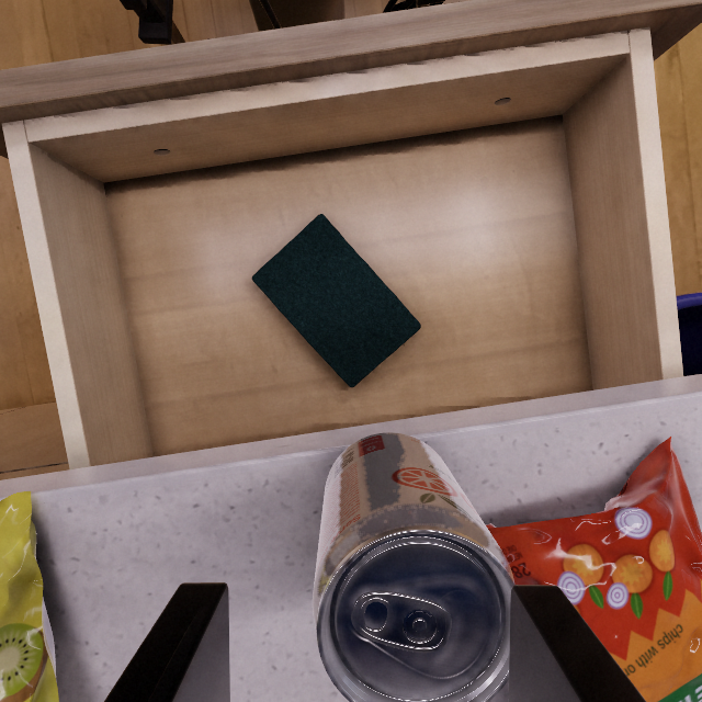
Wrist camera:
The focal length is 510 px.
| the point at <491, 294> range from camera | 381mm |
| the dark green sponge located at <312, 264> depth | 361mm |
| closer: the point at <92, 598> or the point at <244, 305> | The point at <92, 598> |
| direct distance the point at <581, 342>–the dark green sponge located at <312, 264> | 211mm |
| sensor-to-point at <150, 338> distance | 380mm |
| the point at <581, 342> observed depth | 384mm |
